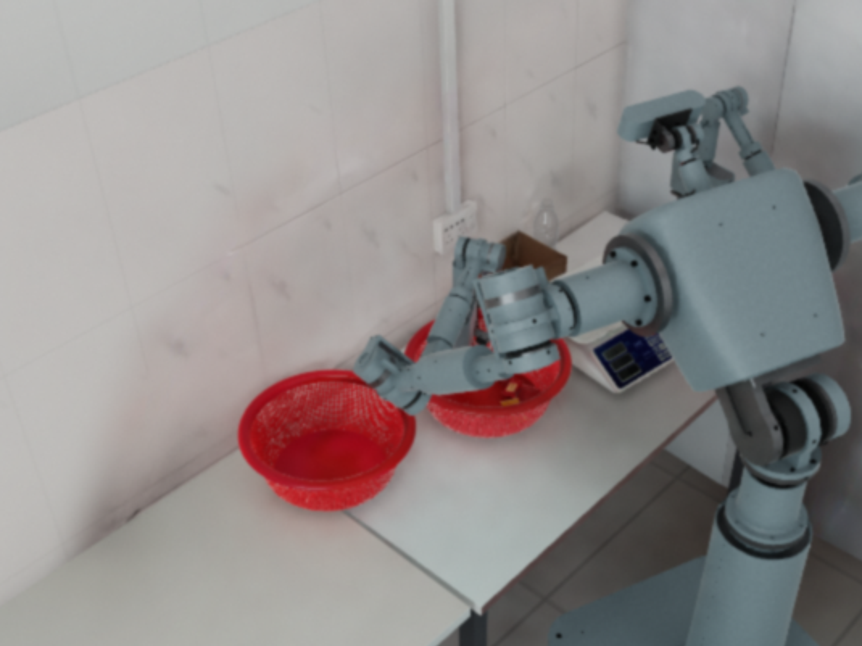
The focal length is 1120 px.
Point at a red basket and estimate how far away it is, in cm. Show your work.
Pixel: (364, 463)
Edge pixels: (259, 393), (386, 484)
Size in the image = sqrt((386 - 259)^2 + (484 - 393)^2) = 156 px
Actual size ≈ 32.4 cm
Distance from the camera = focal length * actual size / size in the image = 1120 * 32.4 / 156 = 232.6 cm
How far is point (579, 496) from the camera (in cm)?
218.5
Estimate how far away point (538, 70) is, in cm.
256.6
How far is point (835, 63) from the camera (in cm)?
236.1
